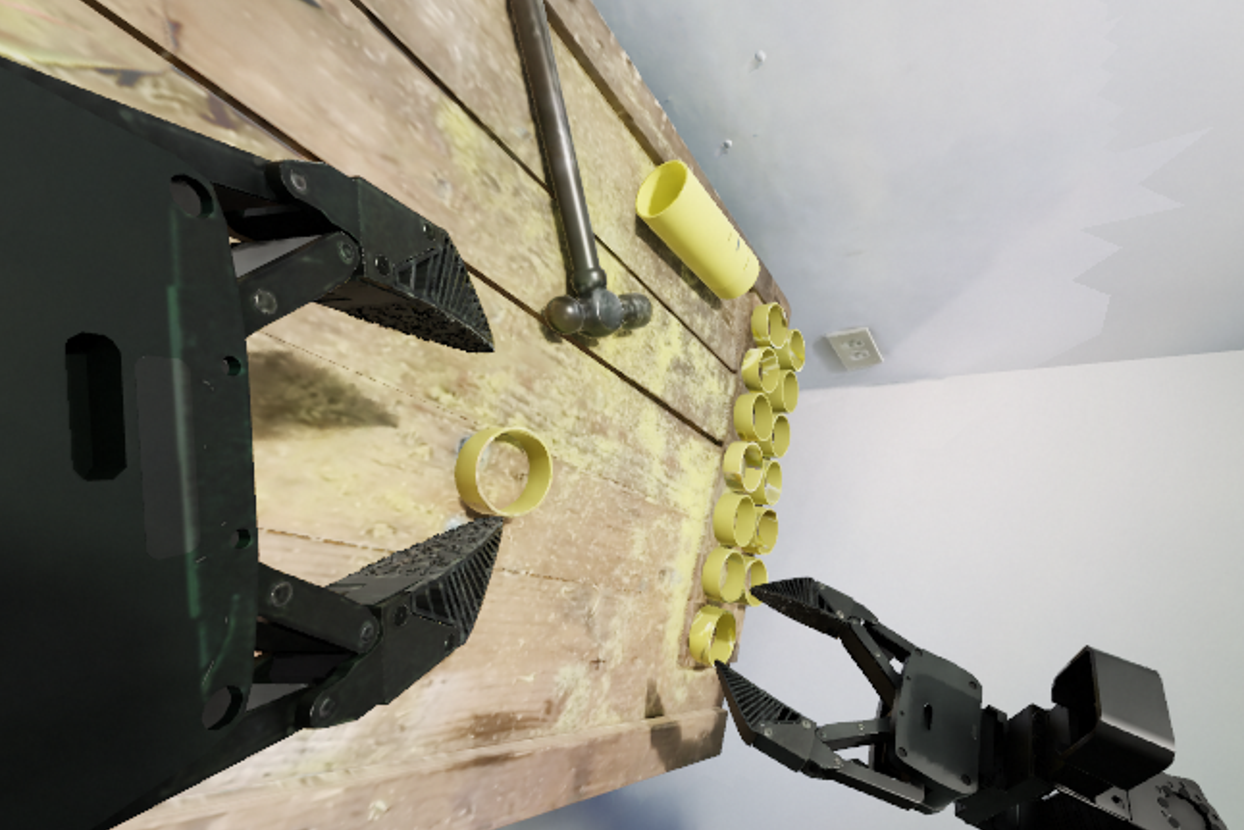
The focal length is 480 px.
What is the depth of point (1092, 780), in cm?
24.1
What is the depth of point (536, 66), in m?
0.29
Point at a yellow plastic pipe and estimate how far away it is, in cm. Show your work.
Position in the image: (661, 193)
Opposite edges: (647, 175), (741, 273)
Size in pixels = √((741 - 647)² + (273 - 175)²) = 136 px
True size ≈ 11.4 cm
Depth = focal length × true size / size in pixels = 480 × 11.4 / 136 = 40.2 cm
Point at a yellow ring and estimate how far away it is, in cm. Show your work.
Position in the image: (465, 463)
Opposite edges: (454, 472), (552, 472)
Size in pixels = 552 - 454 = 98 px
True size ≈ 5.5 cm
Depth = focal length × true size / size in pixels = 480 × 5.5 / 98 = 26.9 cm
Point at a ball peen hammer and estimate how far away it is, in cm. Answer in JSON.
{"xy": [592, 282], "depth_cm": 31.7}
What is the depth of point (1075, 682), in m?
0.26
